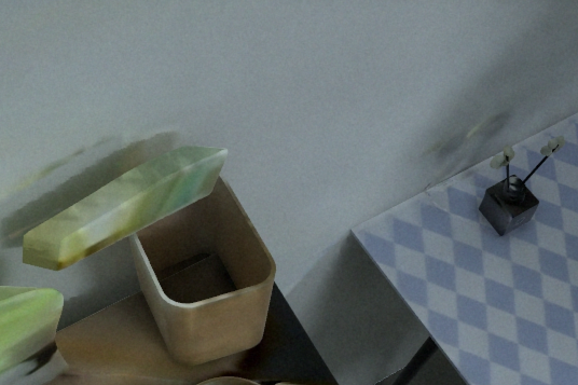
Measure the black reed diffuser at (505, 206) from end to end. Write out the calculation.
Actual size ≈ 5.7 cm
Opposite edges: (488, 221), (528, 188)
Size in the image = √((528 − 488)² + (221 − 188)²) = 52 px
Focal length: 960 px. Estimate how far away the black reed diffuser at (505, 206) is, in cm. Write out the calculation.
Depth = focal length × actual size ÷ size in the image = 960 × 5.7 ÷ 52 = 105.2 cm
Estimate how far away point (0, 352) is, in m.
0.707
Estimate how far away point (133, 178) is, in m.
0.686
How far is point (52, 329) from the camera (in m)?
0.725
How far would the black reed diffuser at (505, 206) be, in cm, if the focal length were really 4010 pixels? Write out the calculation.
Depth = focal length × actual size ÷ size in the image = 4010 × 5.7 ÷ 52 = 439.6 cm
